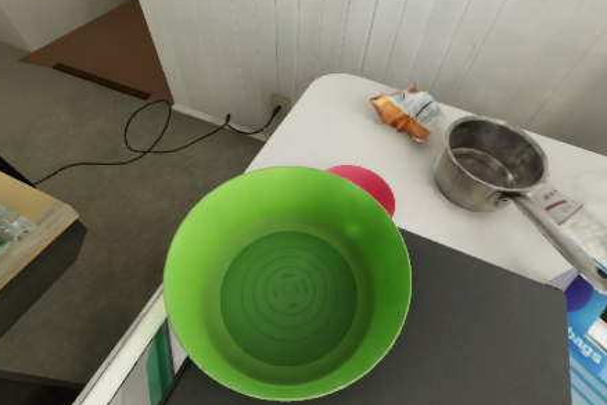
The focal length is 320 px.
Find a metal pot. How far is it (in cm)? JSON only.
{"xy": [509, 158], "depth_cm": 52.7}
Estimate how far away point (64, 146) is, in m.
1.446
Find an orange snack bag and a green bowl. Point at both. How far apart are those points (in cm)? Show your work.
Orange snack bag: at (402, 107), depth ≈ 56.5 cm
Green bowl: at (329, 285), depth ≈ 19.7 cm
Difference in the image plane ≈ 26.3 cm
Depth difference = 56.5 − 19.7 = 36.8 cm
Distance = √(difference in the image plane² + depth difference²) = √(26.3² + 36.8²) = 45.2 cm
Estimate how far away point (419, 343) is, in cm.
18.4
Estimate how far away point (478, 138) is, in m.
0.537
